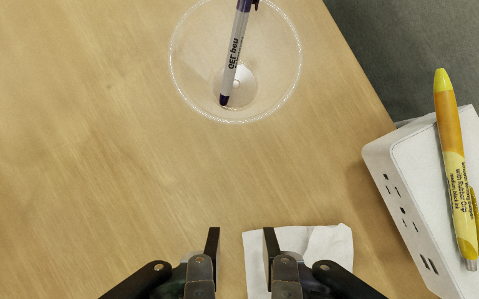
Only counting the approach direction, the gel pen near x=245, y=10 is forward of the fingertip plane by 3.8 centimeters.
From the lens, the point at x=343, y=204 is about 26.7 centimeters away.
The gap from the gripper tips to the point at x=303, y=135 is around 13.5 centimeters.
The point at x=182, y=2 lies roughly 24.0 centimeters from the fingertips.
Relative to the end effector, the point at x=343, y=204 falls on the right.
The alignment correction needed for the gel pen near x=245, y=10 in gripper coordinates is 0.3 centimeters right and 15.9 centimeters up.
